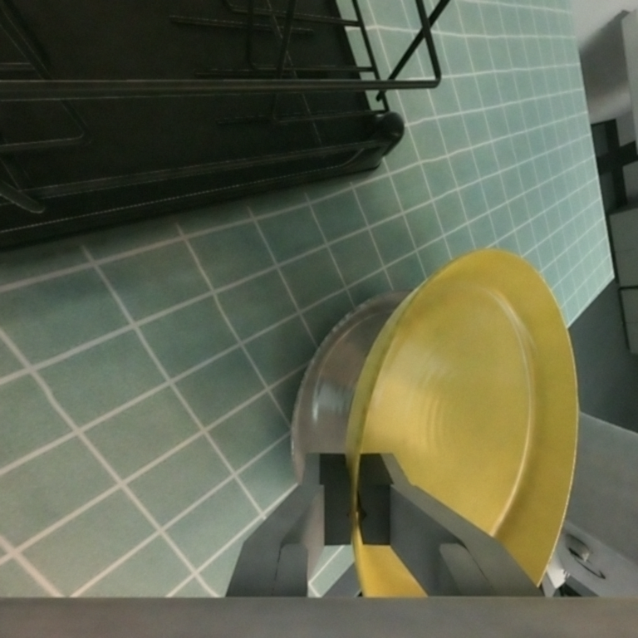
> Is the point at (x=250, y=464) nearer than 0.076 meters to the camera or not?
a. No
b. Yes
a.
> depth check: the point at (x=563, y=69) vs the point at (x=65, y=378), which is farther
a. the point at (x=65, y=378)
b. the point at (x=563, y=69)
b.
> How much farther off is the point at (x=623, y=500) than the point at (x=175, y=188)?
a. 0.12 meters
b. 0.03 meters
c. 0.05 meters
c.
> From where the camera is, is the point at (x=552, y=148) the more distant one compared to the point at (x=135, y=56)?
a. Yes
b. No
a.
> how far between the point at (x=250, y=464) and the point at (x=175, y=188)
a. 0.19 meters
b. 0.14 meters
a.
